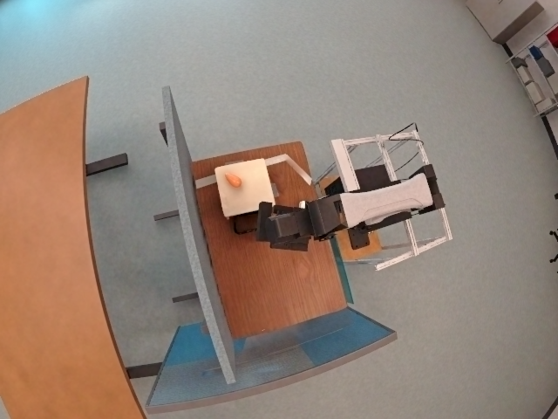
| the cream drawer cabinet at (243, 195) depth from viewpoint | 762 mm. |
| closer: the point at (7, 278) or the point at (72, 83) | The point at (7, 278). |
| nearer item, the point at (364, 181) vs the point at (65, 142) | The point at (65, 142). |
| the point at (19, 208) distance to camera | 686 mm. |
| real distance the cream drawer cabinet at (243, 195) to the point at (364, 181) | 708 mm. |
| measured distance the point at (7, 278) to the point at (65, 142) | 583 mm. |
